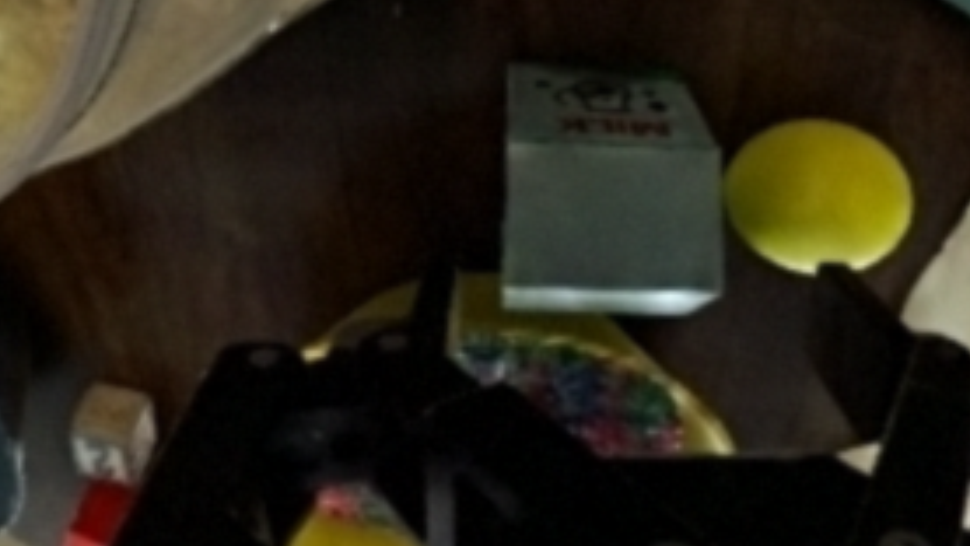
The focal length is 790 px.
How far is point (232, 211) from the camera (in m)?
0.257
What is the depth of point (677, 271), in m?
0.179
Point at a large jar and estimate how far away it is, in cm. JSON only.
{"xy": [169, 1], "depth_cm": 8.9}
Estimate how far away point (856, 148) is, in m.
0.207
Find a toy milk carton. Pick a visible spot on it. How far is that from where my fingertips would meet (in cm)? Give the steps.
Where the fingertips would meet: pixel (635, 277), depth ~ 17.0 cm
Toy milk carton: pixel (590, 145), depth ~ 18.2 cm
Forward = object depth - fingertip depth = 18.2 - 17.0 = 1.2 cm
Right of the fingertips ~ -0.9 cm
Down from the fingertips ~ -3.0 cm
Straight-line distance = sqrt(forward**2 + right**2 + down**2) = sqrt(1.2**2 + (-0.9)**2 + (-3.0)**2) = 3.4 cm
